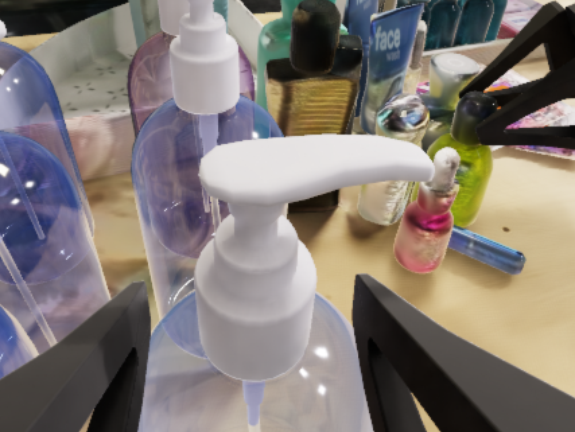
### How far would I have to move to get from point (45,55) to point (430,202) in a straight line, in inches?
14.4 in.

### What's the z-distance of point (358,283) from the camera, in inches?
4.4 in.

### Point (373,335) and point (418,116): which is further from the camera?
Point (418,116).

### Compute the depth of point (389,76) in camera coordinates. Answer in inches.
15.6 in.

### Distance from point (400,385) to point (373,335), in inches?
0.5 in.

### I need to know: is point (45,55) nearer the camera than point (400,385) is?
No.

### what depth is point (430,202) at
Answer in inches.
11.6 in.

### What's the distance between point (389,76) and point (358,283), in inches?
12.6 in.

